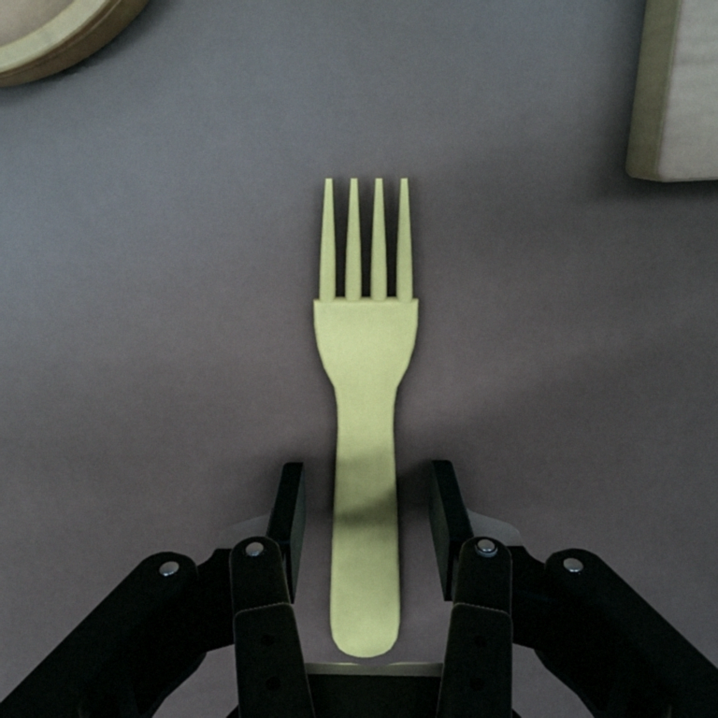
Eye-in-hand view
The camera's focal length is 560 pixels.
(1) From the camera, how far is the yellow fork seen at (x=364, y=520)?
A) 18 centimeters
B) 26 centimeters
C) 12 centimeters
Solution: A) 18 centimeters
(2) From the camera, how far is pixel (x=529, y=210)?
A) 15 centimeters
B) 32 centimeters
Solution: A) 15 centimeters
(3) From the camera, how far is pixel (x=390, y=316)?
A) 15 centimeters
B) 30 centimeters
Solution: A) 15 centimeters
(4) From the camera, how far is pixel (x=626, y=409)?
A) 10 centimeters
B) 17 centimeters
C) 29 centimeters
D) 49 centimeters
Solution: B) 17 centimeters
(5) From the camera, how far is pixel (x=0, y=712)?
A) 23 centimeters
B) 35 centimeters
C) 9 centimeters
D) 15 centimeters
Solution: C) 9 centimeters
(6) From the camera, how far is pixel (x=68, y=267)?
A) 15 centimeters
B) 38 centimeters
C) 24 centimeters
Solution: A) 15 centimeters
(7) how far is the yellow fork seen at (x=364, y=520) from pixel (x=626, y=409) in real life
A) 9 centimeters
B) 20 centimeters
C) 13 centimeters
Solution: A) 9 centimeters
(8) Depth estimate for pixel (x=212, y=460), please.
A) 28 centimeters
B) 17 centimeters
Solution: B) 17 centimeters
